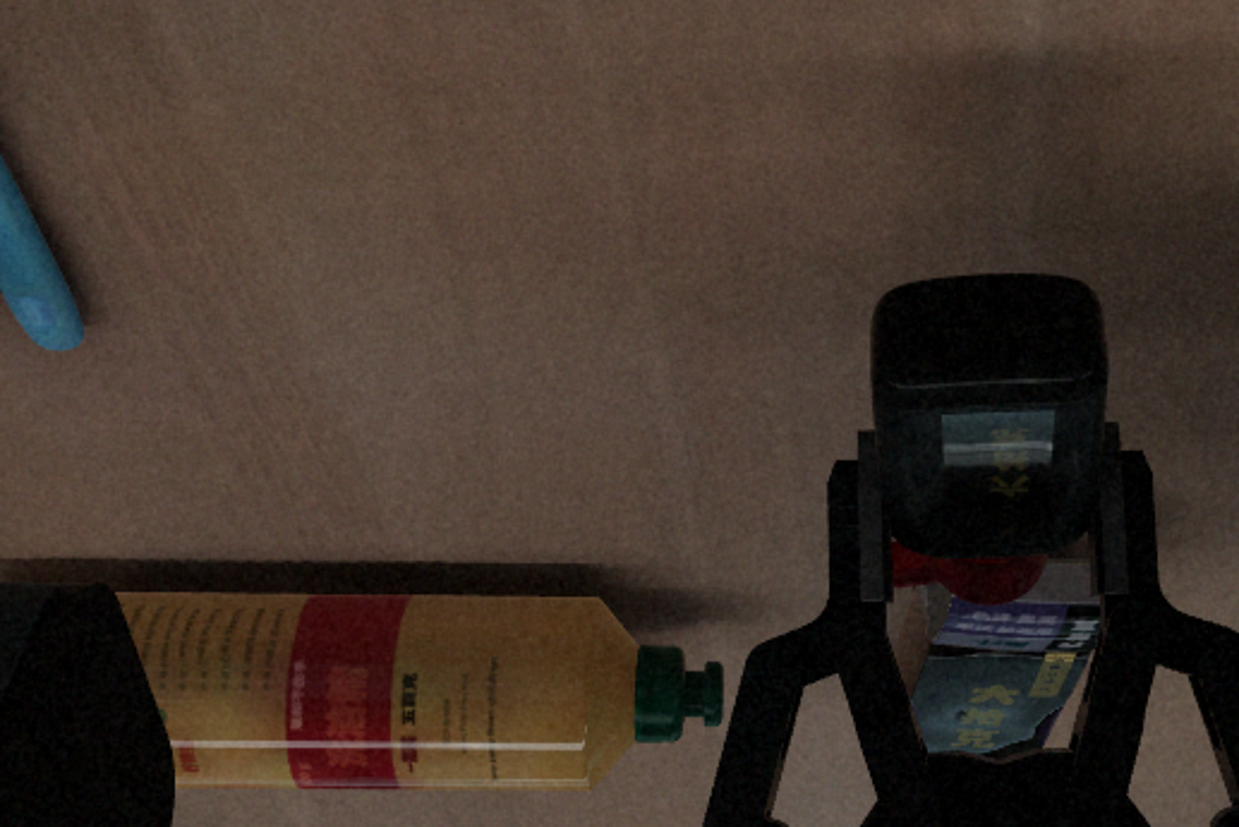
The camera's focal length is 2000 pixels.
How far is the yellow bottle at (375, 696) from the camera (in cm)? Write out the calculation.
Physical span: about 5.8 cm
Endpoints: (375, 788), (377, 594)
Span in the image = sqrt((377 - 375)^2 + (788 - 594)^2) = 194 px
Distance from the camera = focal length * physical span / span in the image = 2000 * 5.8 / 194 = 59.8 cm
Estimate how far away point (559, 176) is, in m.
0.468
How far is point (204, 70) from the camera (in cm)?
43.7
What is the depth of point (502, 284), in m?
0.503
